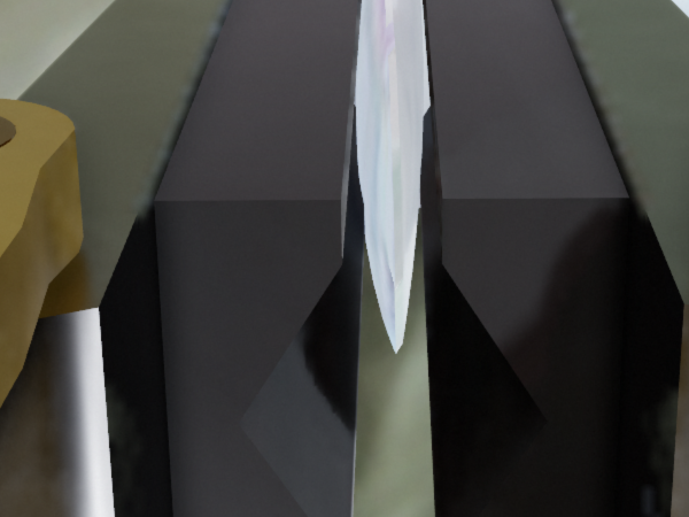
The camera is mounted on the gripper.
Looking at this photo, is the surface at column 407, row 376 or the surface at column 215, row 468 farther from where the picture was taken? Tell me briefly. The surface at column 407, row 376 is the farther one.
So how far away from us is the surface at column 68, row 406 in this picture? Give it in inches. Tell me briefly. About 2.2 inches from the camera.
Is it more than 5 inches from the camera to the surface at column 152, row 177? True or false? False.
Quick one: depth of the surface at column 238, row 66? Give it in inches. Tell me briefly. Close to 3.4 inches.
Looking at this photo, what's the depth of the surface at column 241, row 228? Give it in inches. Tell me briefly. Roughly 2.7 inches from the viewpoint.
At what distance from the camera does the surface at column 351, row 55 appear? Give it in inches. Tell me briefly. Maybe 3.5 inches.
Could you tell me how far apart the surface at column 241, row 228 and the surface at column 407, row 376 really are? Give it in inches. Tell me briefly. About 4.0 inches, straight-line.
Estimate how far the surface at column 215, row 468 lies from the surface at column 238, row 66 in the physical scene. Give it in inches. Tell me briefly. I'd say 0.9 inches.
